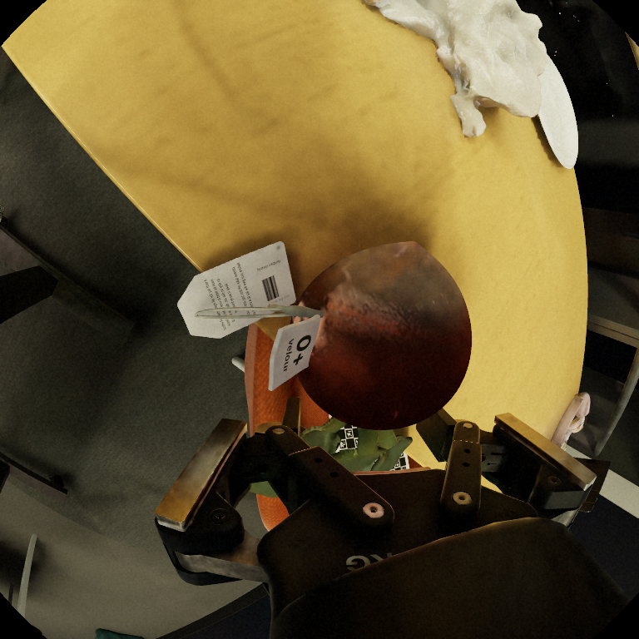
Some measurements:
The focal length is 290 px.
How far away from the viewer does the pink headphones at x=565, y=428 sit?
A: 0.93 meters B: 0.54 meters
B
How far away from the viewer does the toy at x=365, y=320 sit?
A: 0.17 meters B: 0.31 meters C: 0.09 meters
C
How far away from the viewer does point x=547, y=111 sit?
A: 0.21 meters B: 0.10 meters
A
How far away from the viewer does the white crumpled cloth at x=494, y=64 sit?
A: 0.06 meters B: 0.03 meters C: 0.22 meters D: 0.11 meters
D
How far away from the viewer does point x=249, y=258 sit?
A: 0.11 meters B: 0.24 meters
A
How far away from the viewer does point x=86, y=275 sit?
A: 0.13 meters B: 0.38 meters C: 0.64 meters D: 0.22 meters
C
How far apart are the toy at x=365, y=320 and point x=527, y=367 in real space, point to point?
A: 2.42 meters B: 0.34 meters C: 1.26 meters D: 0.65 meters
B
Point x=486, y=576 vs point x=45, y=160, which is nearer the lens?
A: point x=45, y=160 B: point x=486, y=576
B
